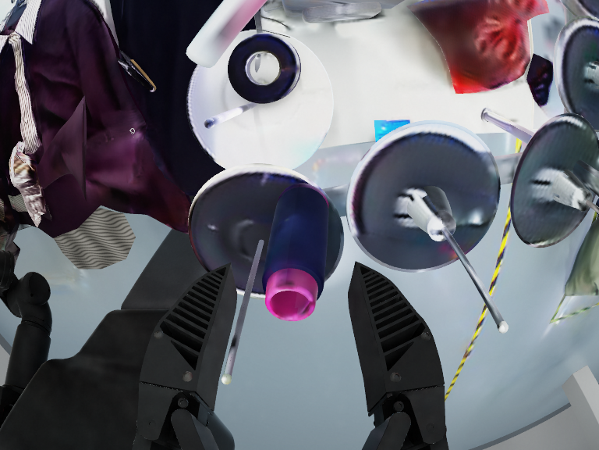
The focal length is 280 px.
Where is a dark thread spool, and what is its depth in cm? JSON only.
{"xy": [293, 272], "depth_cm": 12.5}
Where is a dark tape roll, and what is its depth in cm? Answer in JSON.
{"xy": [285, 79], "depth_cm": 29.6}
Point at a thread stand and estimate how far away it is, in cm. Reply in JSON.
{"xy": [409, 217], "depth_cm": 21.1}
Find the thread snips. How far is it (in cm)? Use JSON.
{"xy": [140, 70], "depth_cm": 36.8}
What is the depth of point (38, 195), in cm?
45.3
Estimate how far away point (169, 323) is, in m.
0.10
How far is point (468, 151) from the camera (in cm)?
18.0
